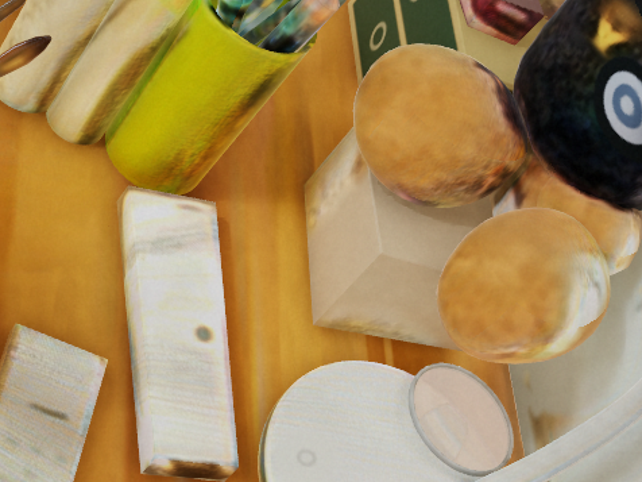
What's the depth to the white remote control at 184,386? Tell me briefly. -> Maybe 672 mm.
Can you estimate how wide the white remote control at 184,386 actually is? Tell me briefly. -> Something like 49 mm.
